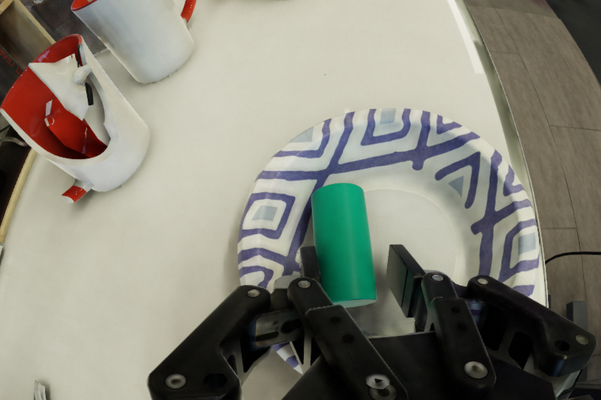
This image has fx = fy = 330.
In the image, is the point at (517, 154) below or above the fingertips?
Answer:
above
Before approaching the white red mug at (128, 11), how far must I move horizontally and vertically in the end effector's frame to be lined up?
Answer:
165 millimetres left / 171 millimetres up
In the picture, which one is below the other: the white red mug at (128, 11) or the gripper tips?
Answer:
the gripper tips
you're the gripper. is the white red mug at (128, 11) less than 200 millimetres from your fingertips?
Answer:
no
